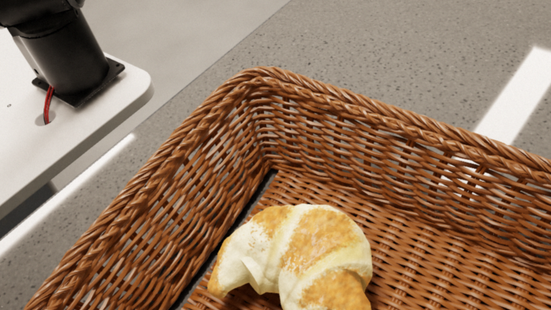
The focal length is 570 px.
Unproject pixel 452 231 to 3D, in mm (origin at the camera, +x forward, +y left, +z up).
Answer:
(347, -108, -47)

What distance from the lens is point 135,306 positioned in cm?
33.7

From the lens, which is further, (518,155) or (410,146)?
(410,146)

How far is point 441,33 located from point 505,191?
21.4 centimetres

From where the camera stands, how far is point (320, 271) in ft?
0.943

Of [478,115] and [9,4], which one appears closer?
[478,115]

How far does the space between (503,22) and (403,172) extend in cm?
21.8

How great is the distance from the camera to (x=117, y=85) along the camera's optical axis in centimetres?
67.7

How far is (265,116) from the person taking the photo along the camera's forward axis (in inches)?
15.59

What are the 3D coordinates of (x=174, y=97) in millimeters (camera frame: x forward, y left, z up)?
(492, 88, 49)

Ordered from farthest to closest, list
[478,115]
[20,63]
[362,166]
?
[20,63], [478,115], [362,166]

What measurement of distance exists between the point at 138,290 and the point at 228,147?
10.9 cm

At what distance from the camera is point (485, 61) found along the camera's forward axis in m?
0.460

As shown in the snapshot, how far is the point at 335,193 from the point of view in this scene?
0.382 m

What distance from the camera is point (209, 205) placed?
37.2 cm

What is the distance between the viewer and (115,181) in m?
0.438

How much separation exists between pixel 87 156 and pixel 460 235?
4.960 feet
